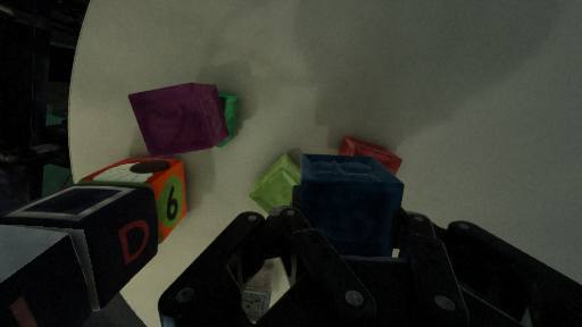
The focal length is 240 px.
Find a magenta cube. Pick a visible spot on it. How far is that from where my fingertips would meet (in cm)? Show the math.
Where the fingertips would meet: pixel (338, 200), depth ≈ 16.9 cm
Magenta cube: pixel (163, 109), depth ≈ 19.5 cm
Forward = object depth − fingertip depth = 19.5 − 16.9 = 2.6 cm
Right of the fingertips ≈ -13.8 cm
Down from the fingertips ≈ -7.0 cm
Distance = √(forward² + right² + down²) = √(2.6² + (-13.8)² + (-7.0)²) = 15.7 cm
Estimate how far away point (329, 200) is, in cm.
13.4
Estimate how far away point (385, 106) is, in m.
0.292
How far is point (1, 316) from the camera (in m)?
0.122
